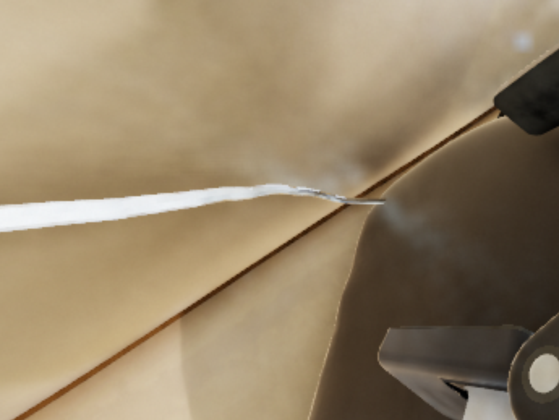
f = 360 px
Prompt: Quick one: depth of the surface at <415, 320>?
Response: 14.8 cm

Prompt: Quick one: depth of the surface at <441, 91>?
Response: 17.1 cm

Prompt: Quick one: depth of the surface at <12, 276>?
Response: 11.9 cm

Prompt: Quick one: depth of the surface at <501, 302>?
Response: 10.2 cm

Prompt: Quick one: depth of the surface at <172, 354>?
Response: 27.3 cm

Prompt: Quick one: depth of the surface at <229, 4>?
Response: 7.7 cm

